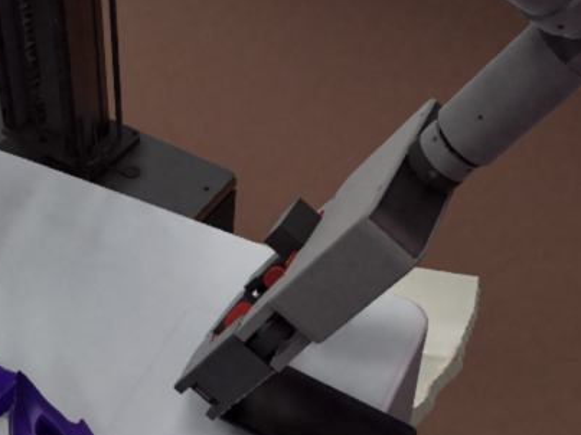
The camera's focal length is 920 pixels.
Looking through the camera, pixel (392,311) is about 3 feet away.
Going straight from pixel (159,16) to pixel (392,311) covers 6 feet.
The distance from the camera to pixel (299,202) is 2 feet.
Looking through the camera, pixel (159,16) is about 9 feet away.
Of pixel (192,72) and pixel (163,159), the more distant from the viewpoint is pixel (192,72).
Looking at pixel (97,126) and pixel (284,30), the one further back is pixel (284,30).
